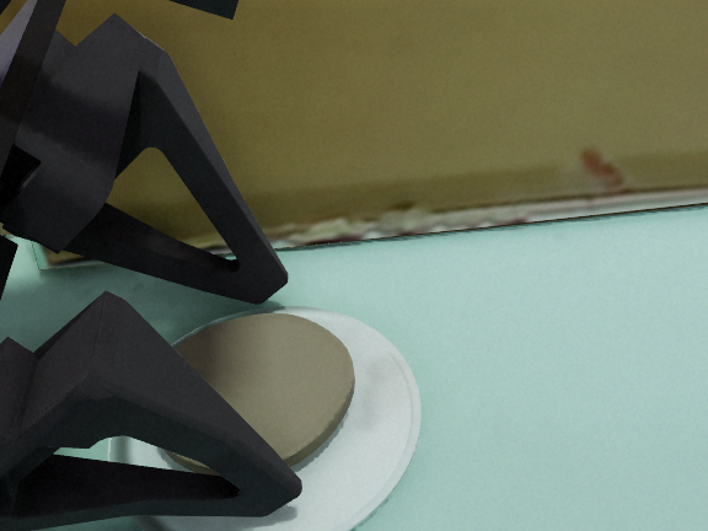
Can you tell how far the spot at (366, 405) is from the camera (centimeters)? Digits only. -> 23.1
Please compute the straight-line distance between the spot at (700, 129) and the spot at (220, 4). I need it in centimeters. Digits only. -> 19.5
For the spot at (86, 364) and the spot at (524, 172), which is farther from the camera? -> spot at (524, 172)
